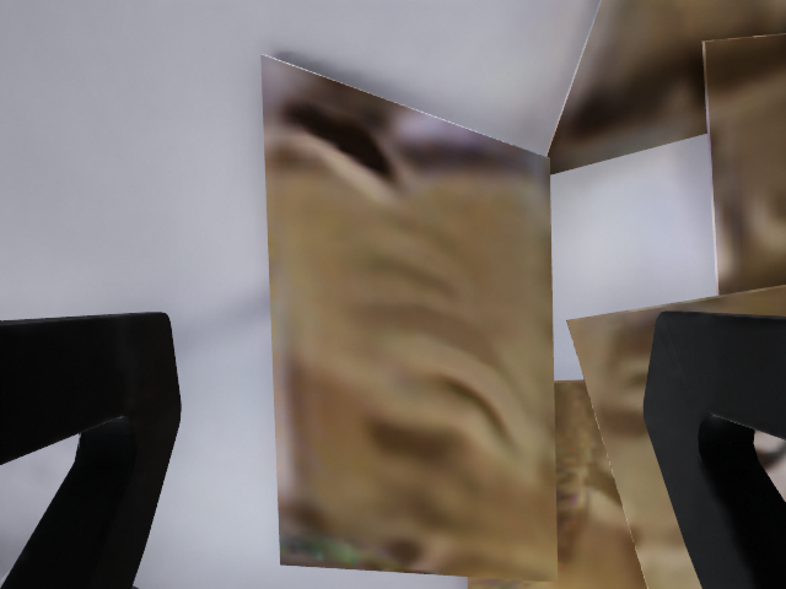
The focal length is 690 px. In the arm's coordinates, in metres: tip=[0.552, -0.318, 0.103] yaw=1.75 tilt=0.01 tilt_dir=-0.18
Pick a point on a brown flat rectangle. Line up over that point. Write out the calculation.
Brown flat rectangle: pixel (359, 306)
Spot straight below the gripper: (410, 308)
Gap right in the image ≈ -0.007 m
Gap up in the image ≈ 0.000 m
Image right, in the arm's axes = (cos(yaw), sin(yaw)) = (cos(1.75), sin(1.75)) = (-0.178, 0.984)
Image up, in the arm's axes = (-sin(yaw), cos(yaw)) = (-0.984, -0.178)
Move = gap right × image right + gap up × image up = -0.007 × (-0.178, 0.984) + 0.000 × (-0.984, -0.178) = (0.001, -0.007) m
Goal = tip + move = (0.552, -0.318) + (0.001, -0.007) = (0.553, -0.325) m
Length of the move = √(0.001² + (-0.007)²) = 0.007 m
Lined up before moving (within 0.02 m)? 0.007 < 0.02, so yes
